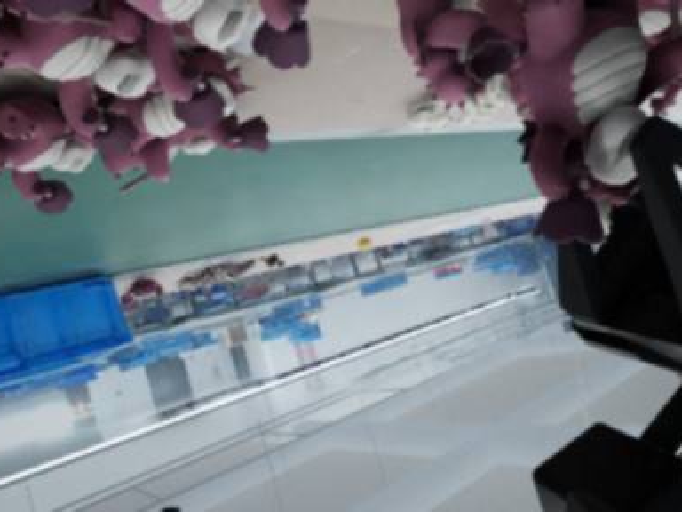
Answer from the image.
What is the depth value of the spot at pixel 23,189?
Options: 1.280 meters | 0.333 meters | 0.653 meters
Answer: 0.333 meters
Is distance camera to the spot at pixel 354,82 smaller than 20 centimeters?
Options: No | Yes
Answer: No
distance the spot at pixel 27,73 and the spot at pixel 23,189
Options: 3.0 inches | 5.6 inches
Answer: 3.0 inches
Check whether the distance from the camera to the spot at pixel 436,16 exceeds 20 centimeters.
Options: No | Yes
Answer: Yes
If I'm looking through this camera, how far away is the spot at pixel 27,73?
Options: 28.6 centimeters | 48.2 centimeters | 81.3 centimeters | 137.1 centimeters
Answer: 28.6 centimeters
